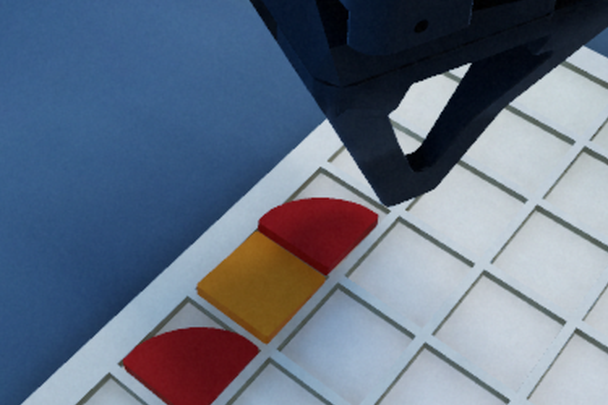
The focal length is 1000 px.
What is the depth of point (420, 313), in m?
0.270
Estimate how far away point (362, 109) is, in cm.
17.3
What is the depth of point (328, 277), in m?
0.275
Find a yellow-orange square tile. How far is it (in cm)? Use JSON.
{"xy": [260, 297], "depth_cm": 26.6}
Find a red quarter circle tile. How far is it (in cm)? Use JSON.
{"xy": [344, 221], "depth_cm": 28.4}
